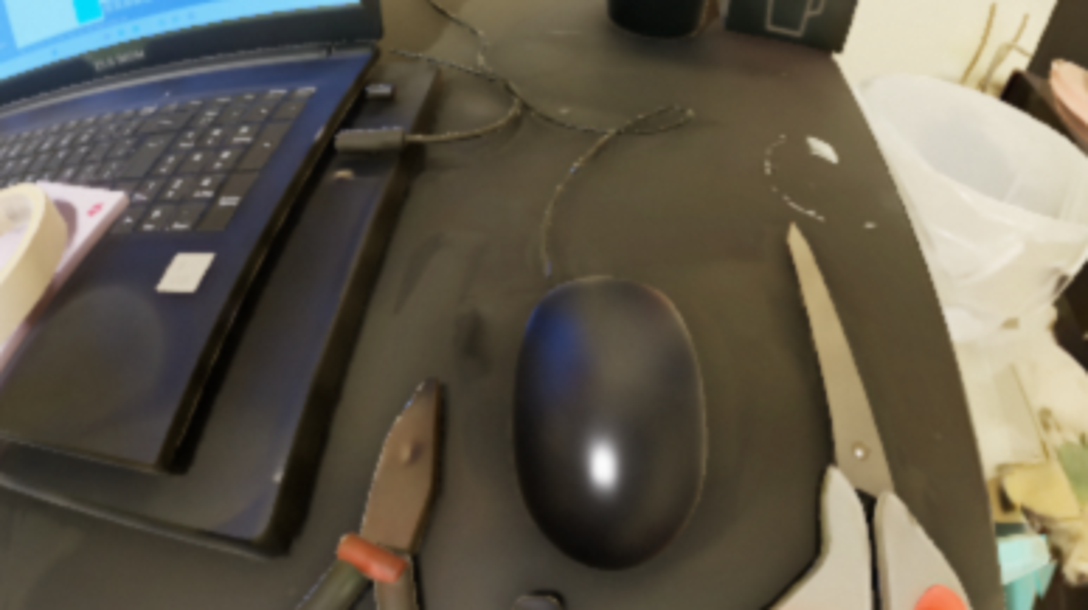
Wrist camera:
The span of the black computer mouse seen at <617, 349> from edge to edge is 5.5 cm.
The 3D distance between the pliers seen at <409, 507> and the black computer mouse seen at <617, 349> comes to 7.4 cm.
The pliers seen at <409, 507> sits 16.8 cm from the camera.
